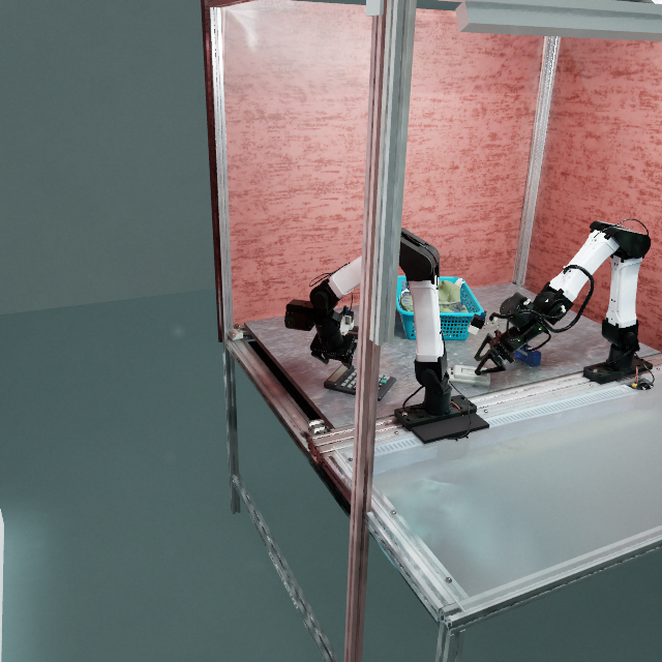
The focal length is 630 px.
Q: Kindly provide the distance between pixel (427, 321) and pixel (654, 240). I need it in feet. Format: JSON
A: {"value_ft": 3.2}
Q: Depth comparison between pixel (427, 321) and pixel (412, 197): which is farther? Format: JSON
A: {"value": "pixel (412, 197)"}
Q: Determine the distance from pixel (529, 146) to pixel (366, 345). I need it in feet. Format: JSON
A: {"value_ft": 5.3}
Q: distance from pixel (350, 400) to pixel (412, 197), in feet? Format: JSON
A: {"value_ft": 2.9}
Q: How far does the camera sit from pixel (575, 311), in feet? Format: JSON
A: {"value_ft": 7.6}
